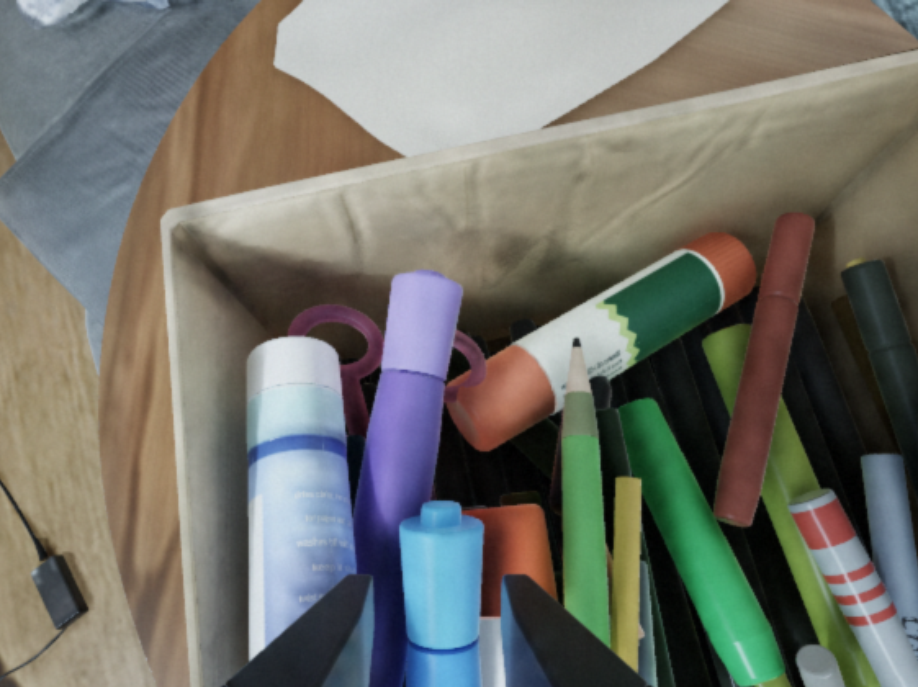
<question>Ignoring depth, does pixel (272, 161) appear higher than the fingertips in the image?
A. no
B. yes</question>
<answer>B.</answer>
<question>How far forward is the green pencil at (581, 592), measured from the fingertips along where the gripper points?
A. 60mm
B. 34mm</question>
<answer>B.</answer>
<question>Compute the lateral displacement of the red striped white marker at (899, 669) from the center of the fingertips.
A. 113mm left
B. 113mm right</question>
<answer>B.</answer>
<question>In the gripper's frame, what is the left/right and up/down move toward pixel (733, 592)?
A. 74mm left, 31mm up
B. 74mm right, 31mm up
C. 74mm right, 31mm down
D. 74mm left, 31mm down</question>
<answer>C.</answer>
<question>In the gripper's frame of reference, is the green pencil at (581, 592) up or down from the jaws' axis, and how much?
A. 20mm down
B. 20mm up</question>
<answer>A.</answer>
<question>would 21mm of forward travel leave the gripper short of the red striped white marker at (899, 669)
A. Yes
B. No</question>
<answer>A.</answer>
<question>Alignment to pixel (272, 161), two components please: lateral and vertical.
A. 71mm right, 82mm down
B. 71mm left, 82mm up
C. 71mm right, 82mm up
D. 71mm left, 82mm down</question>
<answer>B.</answer>
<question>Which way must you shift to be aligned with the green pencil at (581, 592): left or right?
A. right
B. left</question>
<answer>A.</answer>
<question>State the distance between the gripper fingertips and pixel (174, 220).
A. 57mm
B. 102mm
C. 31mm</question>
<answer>B.</answer>
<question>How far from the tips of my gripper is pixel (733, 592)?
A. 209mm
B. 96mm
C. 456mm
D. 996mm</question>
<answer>B.</answer>
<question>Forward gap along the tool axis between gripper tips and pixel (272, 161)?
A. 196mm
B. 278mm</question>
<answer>A.</answer>
